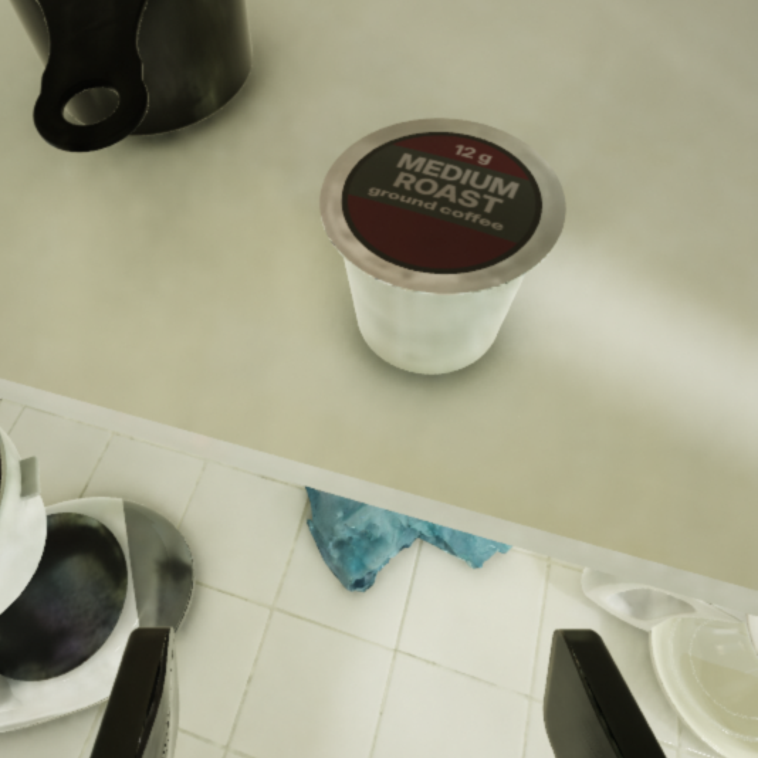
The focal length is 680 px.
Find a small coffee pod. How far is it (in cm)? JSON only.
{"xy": [436, 281], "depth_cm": 12.8}
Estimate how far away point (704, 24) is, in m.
0.235
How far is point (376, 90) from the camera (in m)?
0.231
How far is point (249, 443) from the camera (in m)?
0.162
